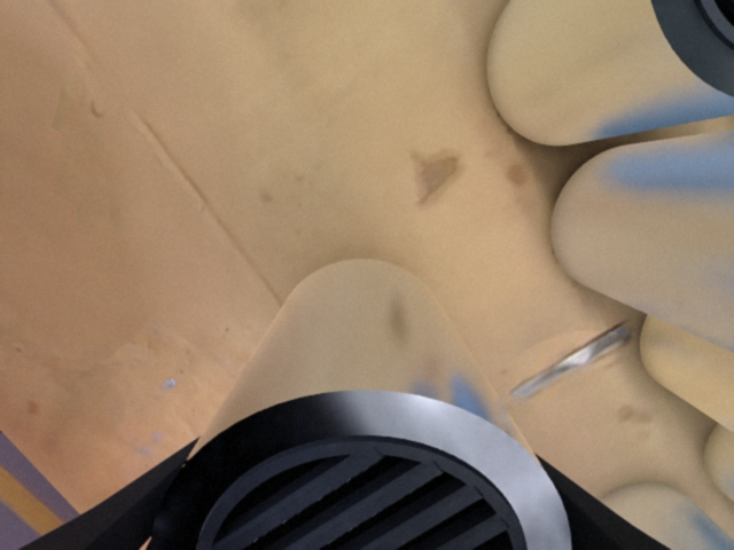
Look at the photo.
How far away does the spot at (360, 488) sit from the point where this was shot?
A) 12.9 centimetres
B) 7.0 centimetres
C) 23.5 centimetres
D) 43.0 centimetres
B)

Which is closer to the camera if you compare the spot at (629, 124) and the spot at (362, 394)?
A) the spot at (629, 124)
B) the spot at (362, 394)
B)

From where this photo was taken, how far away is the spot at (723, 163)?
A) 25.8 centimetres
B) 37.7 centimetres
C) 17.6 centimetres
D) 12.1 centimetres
D)

